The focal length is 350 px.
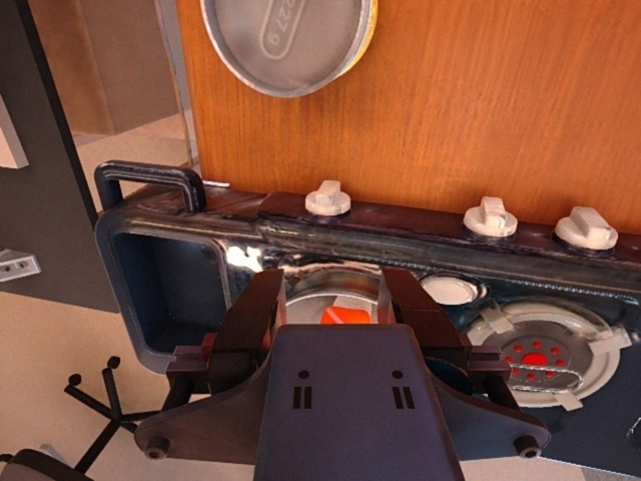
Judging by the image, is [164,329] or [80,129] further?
[80,129]

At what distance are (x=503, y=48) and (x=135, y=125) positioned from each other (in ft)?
1.645

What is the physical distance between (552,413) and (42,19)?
63.6 centimetres

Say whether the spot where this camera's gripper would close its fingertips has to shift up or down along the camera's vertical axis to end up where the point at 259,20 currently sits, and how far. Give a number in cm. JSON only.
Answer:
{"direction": "up", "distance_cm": 11.0}

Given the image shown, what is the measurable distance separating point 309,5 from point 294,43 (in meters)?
0.015

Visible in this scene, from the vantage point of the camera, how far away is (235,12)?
144mm

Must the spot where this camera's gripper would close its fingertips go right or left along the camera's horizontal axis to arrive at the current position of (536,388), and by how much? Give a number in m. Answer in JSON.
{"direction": "right", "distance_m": 0.103}

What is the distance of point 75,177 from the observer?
27.5cm

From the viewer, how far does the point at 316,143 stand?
214 millimetres

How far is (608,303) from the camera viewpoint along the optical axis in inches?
7.12

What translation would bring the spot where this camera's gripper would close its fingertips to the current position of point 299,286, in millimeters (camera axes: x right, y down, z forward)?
(-16, 5, 50)

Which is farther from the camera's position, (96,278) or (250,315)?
(96,278)

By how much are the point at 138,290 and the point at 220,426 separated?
20.6 centimetres

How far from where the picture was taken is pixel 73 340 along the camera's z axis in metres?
1.676

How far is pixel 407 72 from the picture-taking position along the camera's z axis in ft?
0.606

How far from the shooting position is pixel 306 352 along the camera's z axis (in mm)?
65

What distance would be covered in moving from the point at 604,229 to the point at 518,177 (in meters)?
0.049

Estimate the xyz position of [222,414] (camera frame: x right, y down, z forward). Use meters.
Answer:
(-0.023, 0.041, 0.082)

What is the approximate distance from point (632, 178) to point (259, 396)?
0.220 metres

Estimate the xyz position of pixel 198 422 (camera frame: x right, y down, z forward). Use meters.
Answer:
(-0.029, 0.043, 0.083)

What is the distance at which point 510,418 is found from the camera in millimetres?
82

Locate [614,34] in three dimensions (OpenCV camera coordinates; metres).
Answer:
(0.134, -0.093, 0.159)

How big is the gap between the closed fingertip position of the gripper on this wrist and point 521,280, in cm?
10.5

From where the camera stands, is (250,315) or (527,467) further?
(527,467)

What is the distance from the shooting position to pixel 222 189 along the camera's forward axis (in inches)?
9.44

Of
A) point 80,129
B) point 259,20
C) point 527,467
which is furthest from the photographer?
point 527,467

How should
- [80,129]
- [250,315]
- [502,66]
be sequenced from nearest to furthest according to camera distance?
1. [250,315]
2. [502,66]
3. [80,129]
